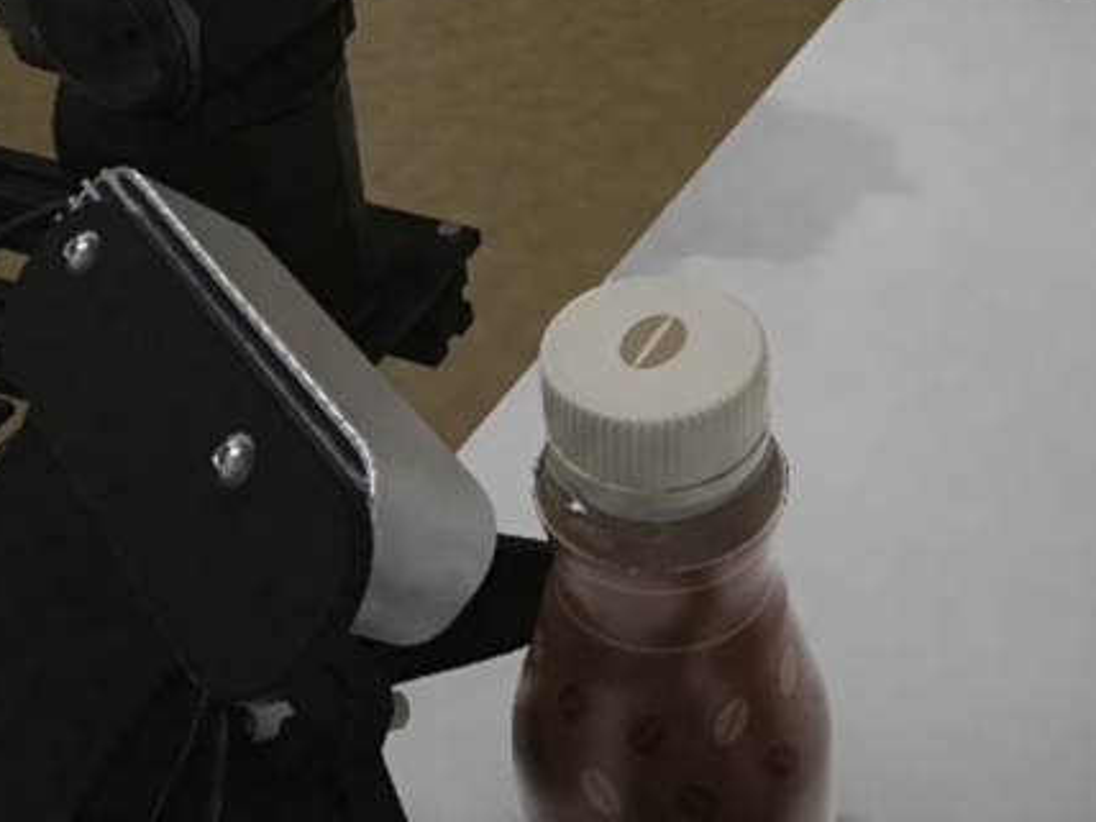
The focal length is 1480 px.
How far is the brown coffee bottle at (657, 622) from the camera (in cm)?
23.7
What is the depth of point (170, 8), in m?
0.40
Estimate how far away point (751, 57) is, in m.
2.08
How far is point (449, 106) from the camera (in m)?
2.01
